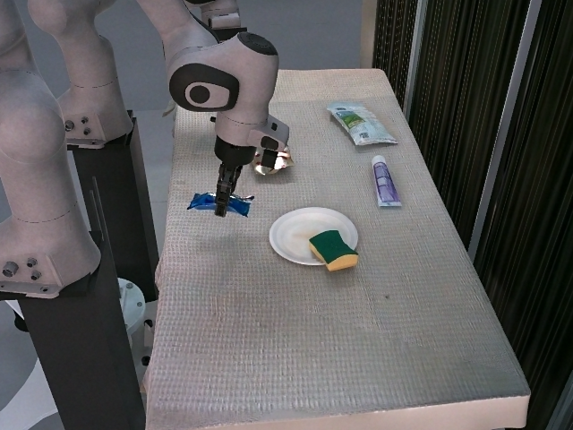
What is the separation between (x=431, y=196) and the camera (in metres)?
1.361

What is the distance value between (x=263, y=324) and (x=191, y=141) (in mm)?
625

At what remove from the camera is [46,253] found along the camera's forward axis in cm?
107.5

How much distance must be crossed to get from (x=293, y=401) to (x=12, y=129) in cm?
56.6

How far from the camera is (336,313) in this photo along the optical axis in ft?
3.572

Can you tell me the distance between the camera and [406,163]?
1465mm

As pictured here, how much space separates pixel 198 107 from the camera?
1.002 m

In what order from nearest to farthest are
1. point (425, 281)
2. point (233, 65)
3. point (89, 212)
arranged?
point (233, 65) → point (425, 281) → point (89, 212)

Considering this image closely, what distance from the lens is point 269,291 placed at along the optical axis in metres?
1.130

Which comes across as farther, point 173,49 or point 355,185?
point 355,185

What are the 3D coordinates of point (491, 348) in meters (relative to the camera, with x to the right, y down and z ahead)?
(0.335, 0.219, 1.026)

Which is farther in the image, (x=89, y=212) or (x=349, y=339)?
(x=89, y=212)

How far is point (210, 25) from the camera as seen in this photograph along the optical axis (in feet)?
4.528

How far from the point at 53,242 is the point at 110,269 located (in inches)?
8.22

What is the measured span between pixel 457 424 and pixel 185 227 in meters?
0.633

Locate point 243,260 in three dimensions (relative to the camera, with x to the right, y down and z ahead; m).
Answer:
(-0.081, 0.086, 1.197)

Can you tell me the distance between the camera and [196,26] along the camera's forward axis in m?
1.051
